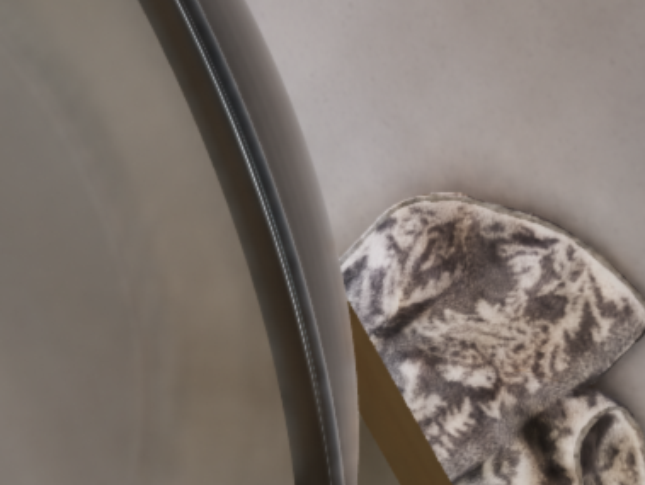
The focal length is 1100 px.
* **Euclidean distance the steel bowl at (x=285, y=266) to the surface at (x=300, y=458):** 3 centimeters
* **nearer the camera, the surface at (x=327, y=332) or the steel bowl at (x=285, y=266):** the steel bowl at (x=285, y=266)
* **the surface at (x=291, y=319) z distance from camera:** 15 centimeters
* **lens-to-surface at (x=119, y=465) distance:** 24 centimeters
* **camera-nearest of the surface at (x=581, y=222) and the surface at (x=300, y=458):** the surface at (x=300, y=458)
